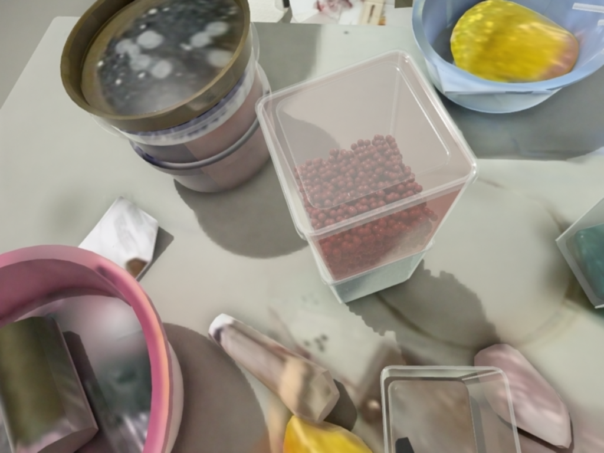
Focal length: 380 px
<question>Is the tapered beige rod at (313, 381) small enough across to fit a 1.2cm opening? True or false?</question>
<answer>False</answer>
<question>how long the tapered beige rod at (313, 381) in real life</question>
<answer>6.8cm</answer>
